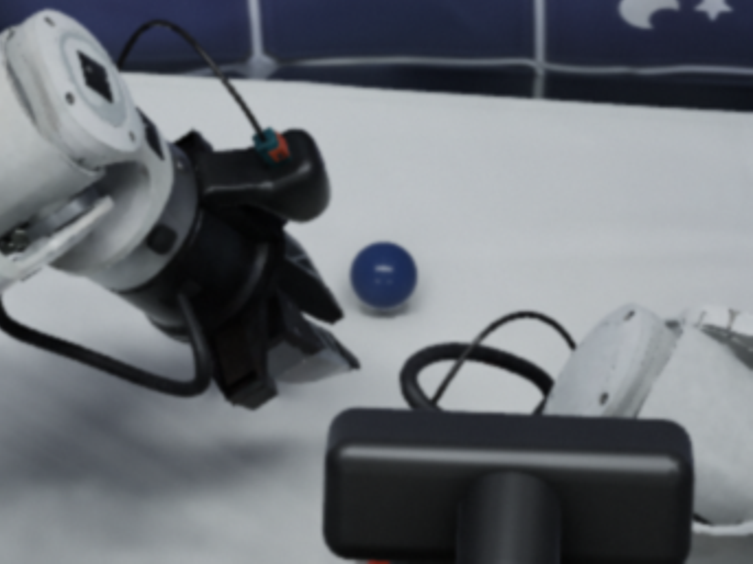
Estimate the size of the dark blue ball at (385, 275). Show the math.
Real size: about 3.4 cm
Endpoints: (349, 275), (417, 275)
Apparent size = 417 - 349 = 68 px
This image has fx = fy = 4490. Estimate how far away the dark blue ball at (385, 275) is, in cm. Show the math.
Depth = focal length * real size / apparent size = 4490 * 3.4 / 68 = 224.5 cm
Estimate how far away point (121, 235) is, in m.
2.01
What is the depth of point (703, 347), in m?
1.89
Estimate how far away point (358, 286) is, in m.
2.27
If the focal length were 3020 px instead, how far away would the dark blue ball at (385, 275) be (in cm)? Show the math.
Depth = focal length * real size / apparent size = 3020 * 3.4 / 68 = 151.0 cm
